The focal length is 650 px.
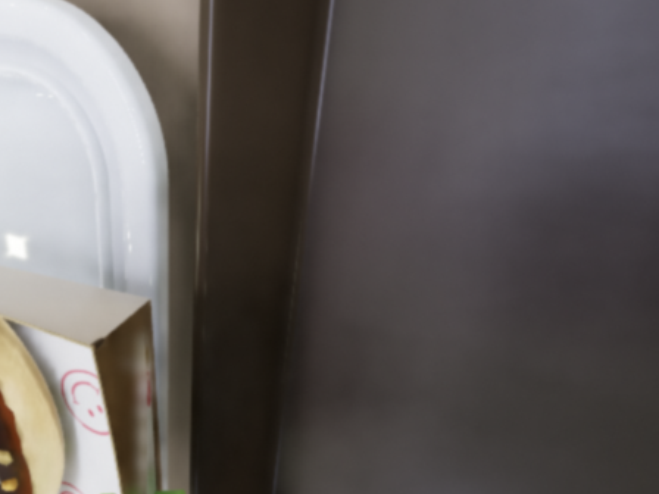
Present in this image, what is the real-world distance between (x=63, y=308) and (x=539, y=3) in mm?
102

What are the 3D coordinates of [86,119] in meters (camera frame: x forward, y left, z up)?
(0.158, 0.060, 0.032)

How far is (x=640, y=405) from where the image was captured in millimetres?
163

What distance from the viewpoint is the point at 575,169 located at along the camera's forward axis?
15.1cm

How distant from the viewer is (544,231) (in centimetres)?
15.7

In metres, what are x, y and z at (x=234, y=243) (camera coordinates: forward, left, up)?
(0.163, 0.024, 0.001)

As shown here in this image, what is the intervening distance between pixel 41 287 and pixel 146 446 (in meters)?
0.042

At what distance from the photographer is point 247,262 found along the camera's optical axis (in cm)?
16.9

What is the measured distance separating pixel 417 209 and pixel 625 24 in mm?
47

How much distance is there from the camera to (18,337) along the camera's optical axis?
0.492ft

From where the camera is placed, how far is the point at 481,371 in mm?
172

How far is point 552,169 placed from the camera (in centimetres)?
15.2

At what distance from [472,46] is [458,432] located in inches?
3.58

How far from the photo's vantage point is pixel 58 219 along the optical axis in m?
0.205

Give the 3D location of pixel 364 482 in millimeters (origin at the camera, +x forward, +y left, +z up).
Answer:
(198, -8, -69)

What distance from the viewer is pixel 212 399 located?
180 mm

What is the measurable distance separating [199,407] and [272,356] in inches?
1.00
